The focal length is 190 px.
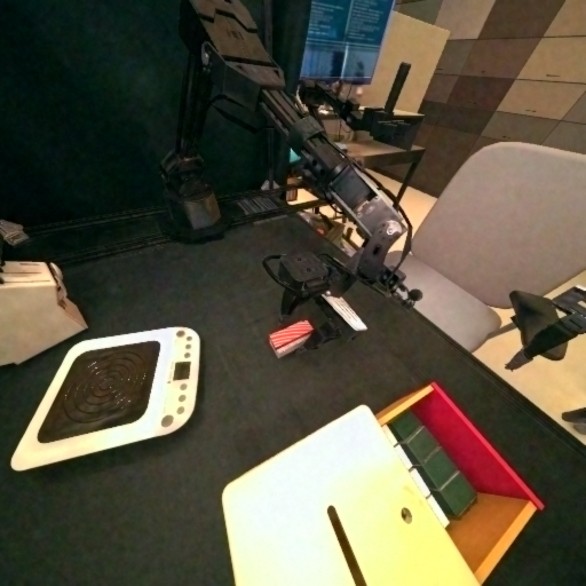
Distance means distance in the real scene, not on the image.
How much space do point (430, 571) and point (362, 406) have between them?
0.10 metres

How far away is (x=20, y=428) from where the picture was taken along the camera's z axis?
0.25 metres

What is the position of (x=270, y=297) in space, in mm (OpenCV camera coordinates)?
(-50, 9, 426)

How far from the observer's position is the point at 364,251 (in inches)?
9.80

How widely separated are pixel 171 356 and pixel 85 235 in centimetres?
51.4

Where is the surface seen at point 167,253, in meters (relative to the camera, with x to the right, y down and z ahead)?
(-0.325, -0.103, 0.497)

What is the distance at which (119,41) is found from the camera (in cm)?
45.3

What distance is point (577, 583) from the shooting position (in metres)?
0.20

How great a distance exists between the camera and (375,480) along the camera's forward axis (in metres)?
0.16

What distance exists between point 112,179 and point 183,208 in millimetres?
270

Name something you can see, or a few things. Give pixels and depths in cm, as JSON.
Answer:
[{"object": "white angular box", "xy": [40, 321], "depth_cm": 28.7}, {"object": "toy tuna slice", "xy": [290, 334], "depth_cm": 33.0}, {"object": "dark green block", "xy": [449, 492], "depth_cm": 20.0}, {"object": "white kitchen appliance", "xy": [156, 379], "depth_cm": 26.9}]

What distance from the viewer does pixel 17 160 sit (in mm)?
427

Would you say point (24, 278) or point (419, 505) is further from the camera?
point (24, 278)

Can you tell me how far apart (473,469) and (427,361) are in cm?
16.6

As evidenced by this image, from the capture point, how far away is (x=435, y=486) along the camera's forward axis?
0.667 ft

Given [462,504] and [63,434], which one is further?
[63,434]

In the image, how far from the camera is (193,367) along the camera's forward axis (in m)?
0.29

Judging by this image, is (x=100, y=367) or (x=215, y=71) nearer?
(x=215, y=71)
